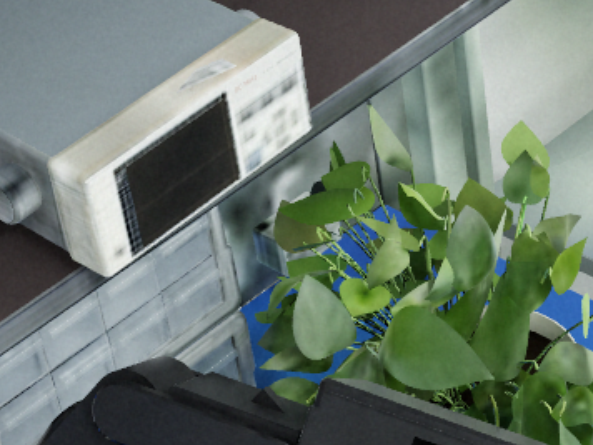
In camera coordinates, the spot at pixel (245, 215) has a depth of 2.12 m.
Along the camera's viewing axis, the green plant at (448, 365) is 1.68 m out.
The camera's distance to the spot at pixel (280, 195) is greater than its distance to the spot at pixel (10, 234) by 0.62 m.
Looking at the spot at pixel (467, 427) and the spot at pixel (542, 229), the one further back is the spot at pixel (542, 229).
